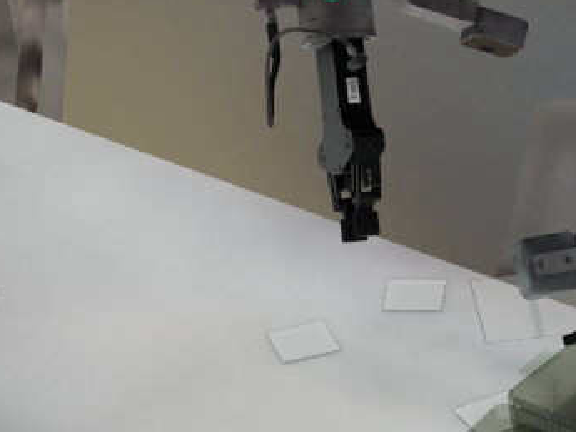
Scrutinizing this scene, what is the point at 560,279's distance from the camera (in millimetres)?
2584

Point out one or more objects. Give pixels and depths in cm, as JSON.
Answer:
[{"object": "small clear panel", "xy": [409, 296], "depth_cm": 303.1}]

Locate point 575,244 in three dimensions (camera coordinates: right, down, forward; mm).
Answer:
(201, 20, 2592)

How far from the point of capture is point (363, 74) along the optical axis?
278.2 centimetres

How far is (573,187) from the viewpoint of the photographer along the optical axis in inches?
118.87

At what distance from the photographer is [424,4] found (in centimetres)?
281.2

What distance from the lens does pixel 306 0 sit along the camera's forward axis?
2788 millimetres

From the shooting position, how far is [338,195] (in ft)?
9.201

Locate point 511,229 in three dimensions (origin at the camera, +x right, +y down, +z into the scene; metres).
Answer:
(0.184, 0.011, 3.048)

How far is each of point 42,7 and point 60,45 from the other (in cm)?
13.8

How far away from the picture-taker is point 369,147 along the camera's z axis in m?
2.754

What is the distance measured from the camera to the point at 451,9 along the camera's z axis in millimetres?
2817
